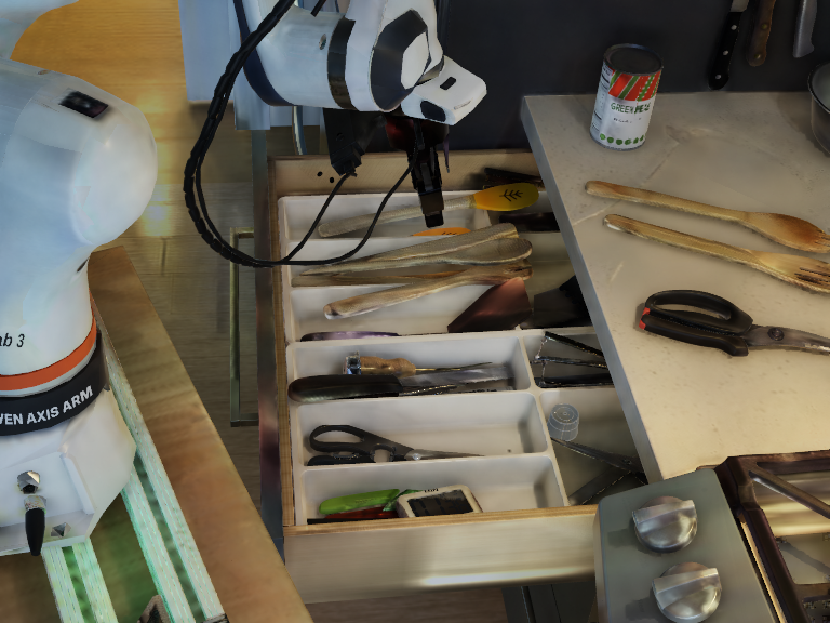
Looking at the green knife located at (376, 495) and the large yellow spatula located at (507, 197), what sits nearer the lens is the green knife.
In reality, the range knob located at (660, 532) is 0.2 ft wide.
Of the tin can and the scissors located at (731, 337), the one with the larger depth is the tin can.
